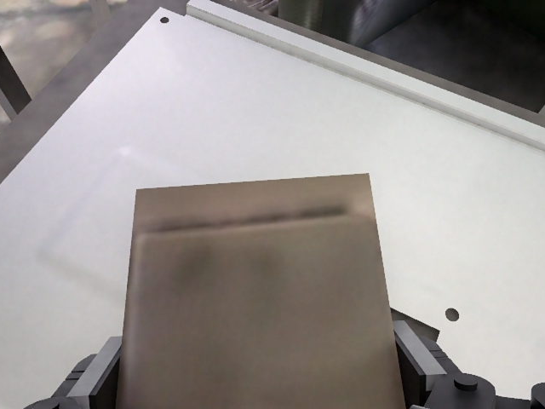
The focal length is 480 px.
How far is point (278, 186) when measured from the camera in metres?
0.154

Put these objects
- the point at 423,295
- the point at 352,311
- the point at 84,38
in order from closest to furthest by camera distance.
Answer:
1. the point at 352,311
2. the point at 423,295
3. the point at 84,38

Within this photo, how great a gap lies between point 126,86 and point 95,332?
0.357 ft

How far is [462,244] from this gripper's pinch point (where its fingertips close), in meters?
0.088

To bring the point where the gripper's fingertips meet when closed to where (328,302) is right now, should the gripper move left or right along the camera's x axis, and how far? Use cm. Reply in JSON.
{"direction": "right", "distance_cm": 2.0}

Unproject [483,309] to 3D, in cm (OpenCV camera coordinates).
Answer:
(7.5, 3.7, 16.8)

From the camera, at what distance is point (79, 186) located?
18.9 cm

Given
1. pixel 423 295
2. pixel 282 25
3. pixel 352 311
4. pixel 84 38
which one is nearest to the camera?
pixel 352 311

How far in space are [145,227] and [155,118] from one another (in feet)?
0.244

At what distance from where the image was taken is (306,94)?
8.39 inches

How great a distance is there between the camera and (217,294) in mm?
137

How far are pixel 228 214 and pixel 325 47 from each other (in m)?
0.111

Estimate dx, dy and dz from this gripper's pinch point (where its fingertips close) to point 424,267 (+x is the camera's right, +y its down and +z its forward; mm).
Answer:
(60, -24, 25)

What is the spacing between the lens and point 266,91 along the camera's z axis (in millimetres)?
213

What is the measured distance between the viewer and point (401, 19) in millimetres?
884

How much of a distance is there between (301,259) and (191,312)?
0.036 m

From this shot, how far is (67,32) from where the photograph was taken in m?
1.044

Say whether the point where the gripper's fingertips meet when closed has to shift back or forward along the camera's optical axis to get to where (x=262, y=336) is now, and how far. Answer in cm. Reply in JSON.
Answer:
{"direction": "back", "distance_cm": 1.9}

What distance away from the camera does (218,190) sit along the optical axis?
153 millimetres

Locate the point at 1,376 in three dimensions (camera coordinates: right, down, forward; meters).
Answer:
(-0.088, 0.056, 0.156)

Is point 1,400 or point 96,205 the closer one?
point 1,400

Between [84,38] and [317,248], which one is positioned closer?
[317,248]

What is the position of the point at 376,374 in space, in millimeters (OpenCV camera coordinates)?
(28, 46, 127)

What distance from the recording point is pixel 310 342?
131 mm

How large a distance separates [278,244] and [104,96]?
0.383ft

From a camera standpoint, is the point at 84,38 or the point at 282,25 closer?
the point at 282,25

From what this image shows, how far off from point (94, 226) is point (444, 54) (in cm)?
83.0
